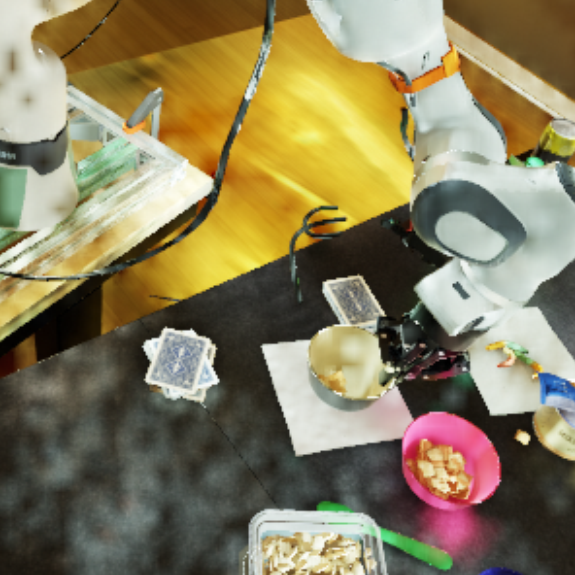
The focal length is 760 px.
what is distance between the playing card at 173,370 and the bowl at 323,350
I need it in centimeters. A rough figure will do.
I'd say 20 cm.
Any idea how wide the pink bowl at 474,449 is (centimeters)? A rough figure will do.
I'd estimate 11 cm.
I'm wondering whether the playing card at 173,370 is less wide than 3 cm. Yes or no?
no
